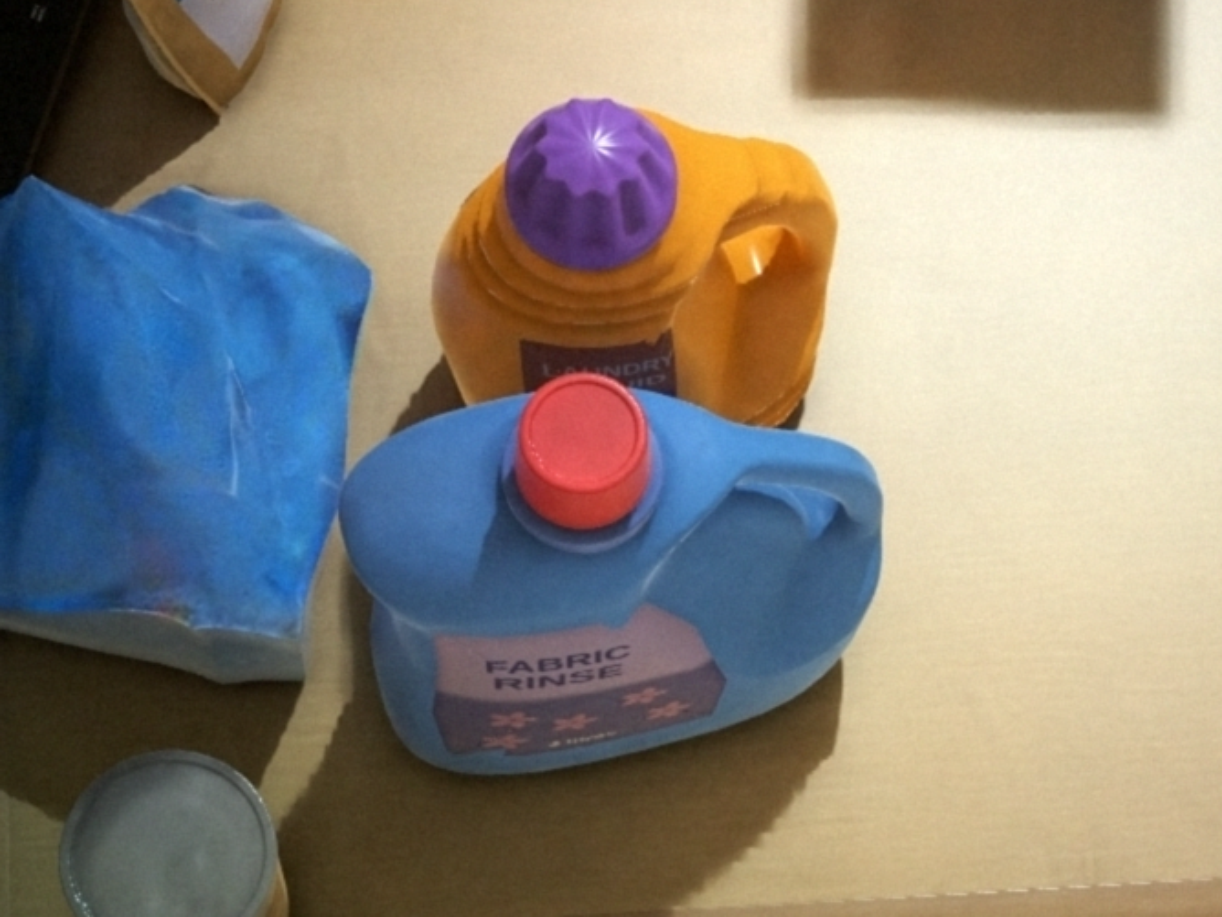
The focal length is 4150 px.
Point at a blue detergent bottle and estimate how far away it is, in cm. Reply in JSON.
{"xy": [580, 564], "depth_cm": 165.7}
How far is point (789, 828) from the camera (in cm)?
187.4
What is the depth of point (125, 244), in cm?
181.8
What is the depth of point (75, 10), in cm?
196.3
